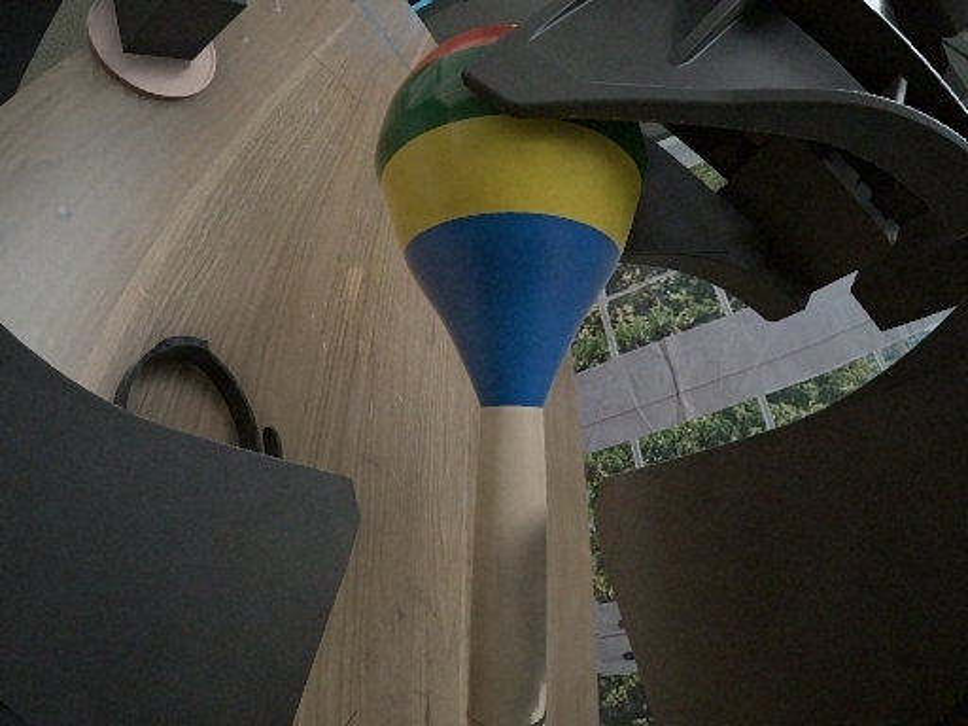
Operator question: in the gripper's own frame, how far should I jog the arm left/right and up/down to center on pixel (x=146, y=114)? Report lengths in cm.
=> 17 centimetres left, 10 centimetres up
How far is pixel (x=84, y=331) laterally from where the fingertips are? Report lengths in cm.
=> 16 centimetres left
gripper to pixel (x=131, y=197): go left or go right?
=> Left
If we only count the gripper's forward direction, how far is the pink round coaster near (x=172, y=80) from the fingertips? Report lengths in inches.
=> 7 inches
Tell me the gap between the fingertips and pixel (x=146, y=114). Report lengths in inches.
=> 10 inches
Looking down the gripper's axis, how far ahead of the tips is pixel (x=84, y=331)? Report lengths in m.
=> 0.06 metres
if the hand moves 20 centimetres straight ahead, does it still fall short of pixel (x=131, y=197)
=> No
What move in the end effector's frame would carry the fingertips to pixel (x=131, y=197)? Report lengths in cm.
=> 16 centimetres left, 6 centimetres up, 11 centimetres forward
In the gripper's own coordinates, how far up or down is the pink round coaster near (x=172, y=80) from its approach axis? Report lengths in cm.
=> 13 centimetres up
